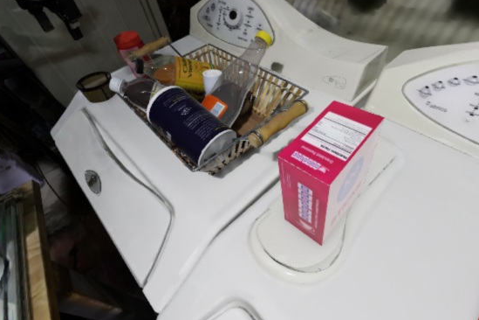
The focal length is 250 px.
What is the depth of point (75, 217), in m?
1.53
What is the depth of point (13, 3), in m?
1.33
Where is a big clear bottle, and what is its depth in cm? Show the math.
Location: (224, 90)
Edges: (226, 69), (251, 86)
Apparent span = sqrt((251 - 226)^2 + (86 - 69)^2) = 30 px
Real span ≈ 6.2 cm
Distance from the camera = focal length * real span / apparent span = 250 * 6.2 / 30 = 51.7 cm
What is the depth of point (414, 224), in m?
0.36
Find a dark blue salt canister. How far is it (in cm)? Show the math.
Location: (166, 111)
Edges: (171, 142), (204, 106)
Apparent span = sqrt((204 - 171)^2 + (142 - 106)^2) = 49 px
Real span ≈ 8.1 cm
Distance from the camera = focal length * real span / apparent span = 250 * 8.1 / 49 = 41.3 cm
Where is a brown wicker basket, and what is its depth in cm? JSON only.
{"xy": [245, 128], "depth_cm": 53.4}
